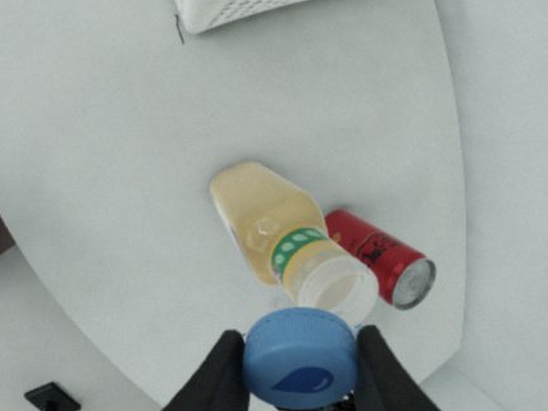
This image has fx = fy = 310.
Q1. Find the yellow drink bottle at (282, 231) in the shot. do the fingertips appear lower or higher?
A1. lower

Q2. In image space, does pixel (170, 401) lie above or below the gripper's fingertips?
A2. below

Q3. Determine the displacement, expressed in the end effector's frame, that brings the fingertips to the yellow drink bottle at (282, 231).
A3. left: 1.2 cm, down: 1.2 cm and forward: 10.4 cm

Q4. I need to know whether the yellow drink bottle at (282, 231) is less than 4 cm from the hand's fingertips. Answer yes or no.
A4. no

